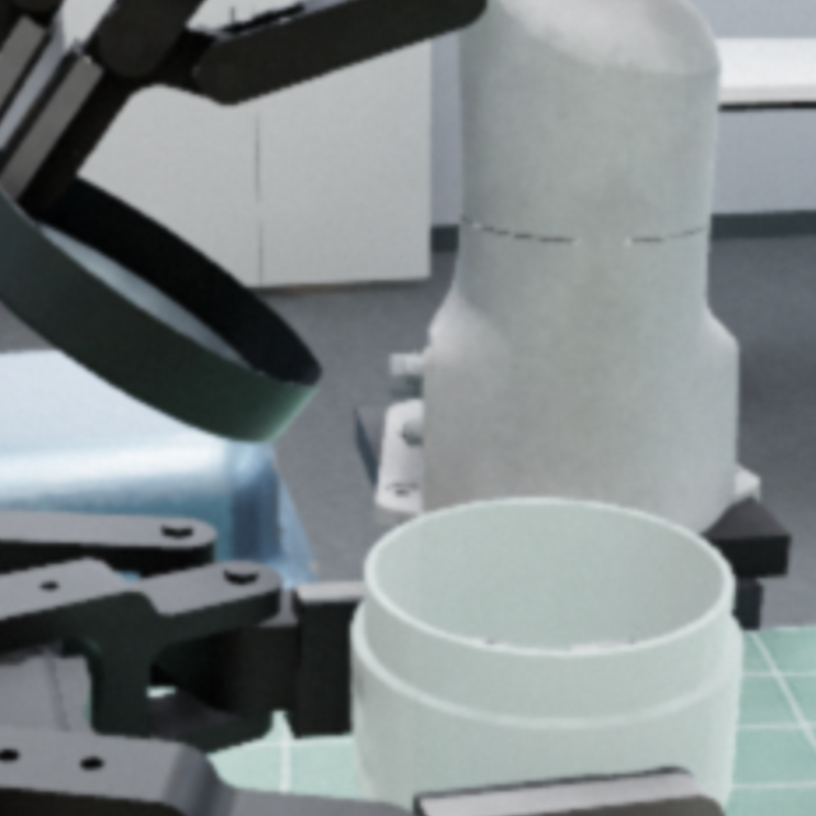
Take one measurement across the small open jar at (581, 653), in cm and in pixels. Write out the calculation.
Physical size ≈ 5.0 cm
Opposite edges: (350, 656), (742, 651)
Apparent size = √((742 − 350)² + (656 − 651)²) = 392 px
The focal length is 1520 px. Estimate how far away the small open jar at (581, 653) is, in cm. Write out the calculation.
Distance from the camera = focal length × physical size / apparent size = 1520 × 5.0 / 392 = 19.4 cm
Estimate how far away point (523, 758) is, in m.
0.180
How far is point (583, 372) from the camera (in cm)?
64.2
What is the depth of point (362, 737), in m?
0.197
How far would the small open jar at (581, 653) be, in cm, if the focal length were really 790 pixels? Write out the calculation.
Distance from the camera = focal length × physical size / apparent size = 790 × 5.0 / 392 = 10.1 cm
